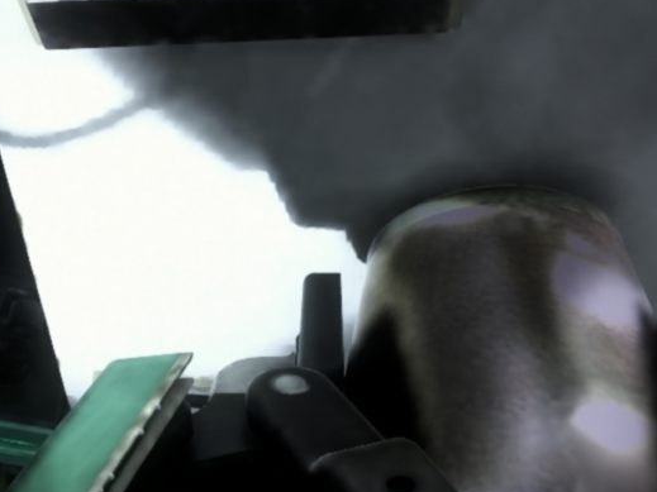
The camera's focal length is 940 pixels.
> How far is the spot at pixel x=389, y=49 from where the picture was taken? I need it in centimeters.
13.8 cm
> How far does the spot at pixel x=147, y=305 lie from the point of view of this shot? I need it in centimeters.
20.3 cm
> What depth would a depth sensor at the camera report for the spot at pixel x=467, y=449? I need it in centimeters.
13.0 cm
> please estimate depth for the spot at pixel x=504, y=264
I need it in centimeters.
15.0 cm
> Say how far the spot at pixel x=147, y=305 is from the spot at pixel x=467, y=449. I need it in centimeters.
9.5 cm
> Going by depth from the camera, is the spot at pixel x=117, y=14 the nearer one relative to the spot at pixel x=652, y=171?
Yes
> Find the distance between the spot at pixel x=96, y=388 and the spot at pixel x=652, y=171. I need it in centimeters.
10.4 cm
> Please give distance of the spot at pixel x=389, y=49 from the spot at pixel x=504, y=264. I need it in centimeters.
3.9 cm
